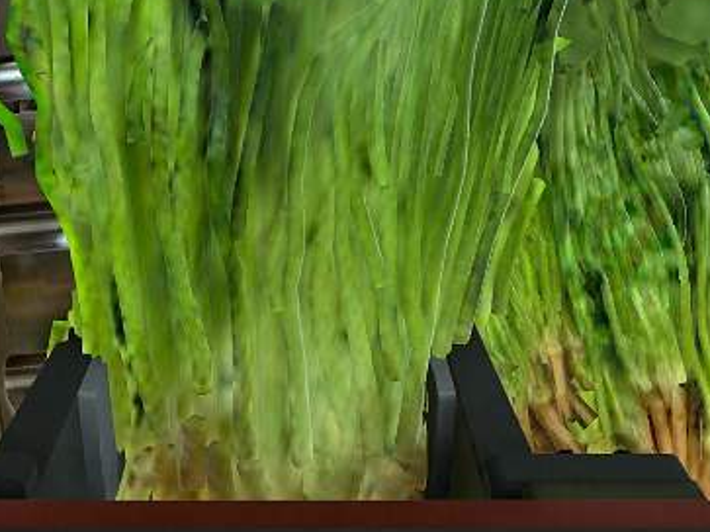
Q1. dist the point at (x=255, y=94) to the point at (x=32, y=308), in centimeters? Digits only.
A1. 105.8

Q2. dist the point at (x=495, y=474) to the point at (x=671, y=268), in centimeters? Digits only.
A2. 22.2

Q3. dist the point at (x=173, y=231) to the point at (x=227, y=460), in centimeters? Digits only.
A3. 4.1

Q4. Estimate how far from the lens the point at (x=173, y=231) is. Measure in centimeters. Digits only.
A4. 15.6

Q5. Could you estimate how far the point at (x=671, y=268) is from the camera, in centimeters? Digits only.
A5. 33.1

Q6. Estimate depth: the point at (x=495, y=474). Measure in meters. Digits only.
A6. 0.129

